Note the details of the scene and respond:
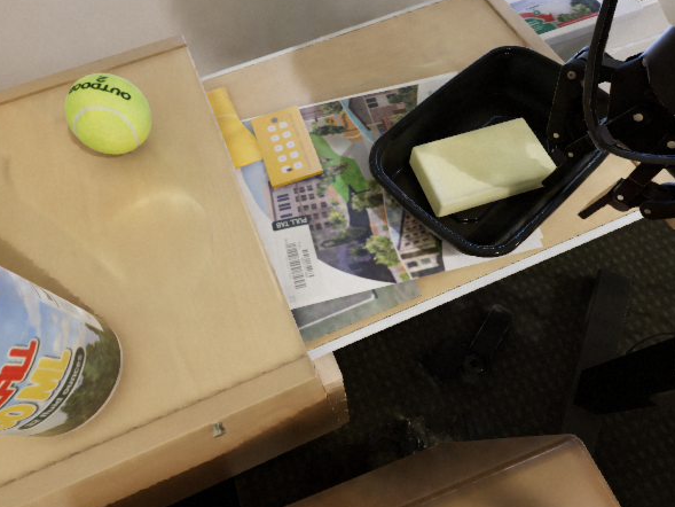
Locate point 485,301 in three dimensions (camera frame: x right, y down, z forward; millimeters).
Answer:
(379, 122, 1076)

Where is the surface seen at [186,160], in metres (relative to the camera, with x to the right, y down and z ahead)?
(-0.139, -0.085, 0.381)

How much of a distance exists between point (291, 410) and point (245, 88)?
345 mm

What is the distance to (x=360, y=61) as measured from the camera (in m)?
0.48

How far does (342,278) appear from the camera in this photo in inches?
14.11

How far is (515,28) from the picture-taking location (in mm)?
485

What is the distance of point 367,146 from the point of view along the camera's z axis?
1.375 ft

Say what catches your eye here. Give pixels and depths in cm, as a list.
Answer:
- pale yellow sponge (441, 171): 37.2 cm
- green ball (106, 114): 33.5 cm
- yellow rectangular box (290, 151): 41.2 cm

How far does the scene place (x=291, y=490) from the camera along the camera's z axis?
906 mm

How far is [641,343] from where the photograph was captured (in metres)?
1.01

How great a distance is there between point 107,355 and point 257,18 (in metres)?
0.47

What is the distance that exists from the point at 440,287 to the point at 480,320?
76.0 centimetres

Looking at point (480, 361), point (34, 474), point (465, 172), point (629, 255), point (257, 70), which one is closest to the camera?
point (34, 474)

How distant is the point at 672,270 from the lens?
43.12 inches

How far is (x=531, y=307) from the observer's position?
3.492 ft

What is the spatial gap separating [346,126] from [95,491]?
0.39m

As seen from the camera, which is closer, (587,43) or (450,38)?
(450,38)

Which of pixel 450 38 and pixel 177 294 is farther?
pixel 450 38
